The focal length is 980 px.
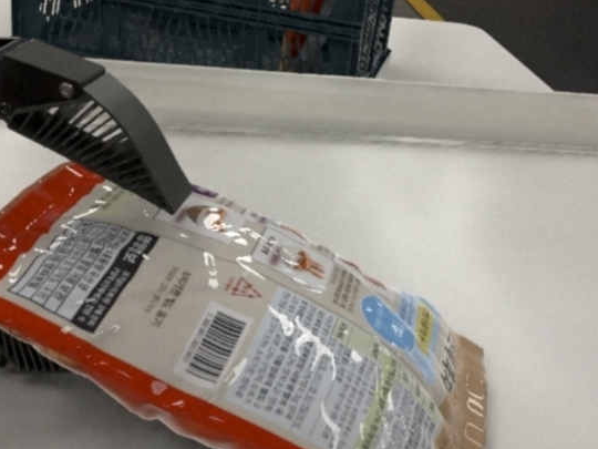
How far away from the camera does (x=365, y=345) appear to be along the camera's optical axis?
0.370 metres

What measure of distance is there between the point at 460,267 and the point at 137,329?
273mm

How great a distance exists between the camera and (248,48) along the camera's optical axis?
0.784 metres

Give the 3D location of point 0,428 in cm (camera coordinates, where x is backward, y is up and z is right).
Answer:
(-38.8, -8.0, -11.7)

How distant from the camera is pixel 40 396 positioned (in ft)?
1.345

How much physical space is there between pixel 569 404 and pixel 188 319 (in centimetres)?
20.0

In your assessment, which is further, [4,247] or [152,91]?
[152,91]

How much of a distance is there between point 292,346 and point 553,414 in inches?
6.04

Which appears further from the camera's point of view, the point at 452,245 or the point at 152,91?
the point at 152,91

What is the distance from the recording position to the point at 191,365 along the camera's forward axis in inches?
13.23

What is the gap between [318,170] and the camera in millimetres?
678

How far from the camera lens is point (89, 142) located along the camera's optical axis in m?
0.377

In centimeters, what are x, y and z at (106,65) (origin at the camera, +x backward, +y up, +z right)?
(-69.7, 11.2, -13.5)

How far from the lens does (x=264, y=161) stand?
26.84 inches

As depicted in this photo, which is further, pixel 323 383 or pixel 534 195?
pixel 534 195

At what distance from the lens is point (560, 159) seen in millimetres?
760

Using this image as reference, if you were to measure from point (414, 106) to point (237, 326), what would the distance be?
1.417 feet

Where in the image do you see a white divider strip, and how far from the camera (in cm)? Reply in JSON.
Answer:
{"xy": [526, 128], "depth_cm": 77.0}
